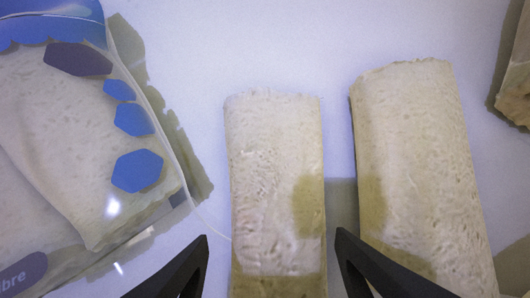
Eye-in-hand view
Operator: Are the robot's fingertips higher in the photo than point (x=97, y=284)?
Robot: yep
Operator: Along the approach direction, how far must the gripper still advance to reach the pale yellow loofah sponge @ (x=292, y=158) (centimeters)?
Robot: 2.3
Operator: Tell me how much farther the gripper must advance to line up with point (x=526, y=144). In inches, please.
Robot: 2.4
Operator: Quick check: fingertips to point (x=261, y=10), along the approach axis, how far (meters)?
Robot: 0.121
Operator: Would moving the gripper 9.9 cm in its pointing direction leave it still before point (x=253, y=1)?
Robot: yep
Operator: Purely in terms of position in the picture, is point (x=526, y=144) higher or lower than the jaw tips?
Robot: higher
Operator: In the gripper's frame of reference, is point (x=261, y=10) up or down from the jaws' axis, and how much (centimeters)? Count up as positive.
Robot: +13.4
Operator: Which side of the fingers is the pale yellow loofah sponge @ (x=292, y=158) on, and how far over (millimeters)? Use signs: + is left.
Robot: -13
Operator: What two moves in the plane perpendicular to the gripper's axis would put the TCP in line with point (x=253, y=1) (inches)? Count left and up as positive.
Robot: (+0.5, +5.6)
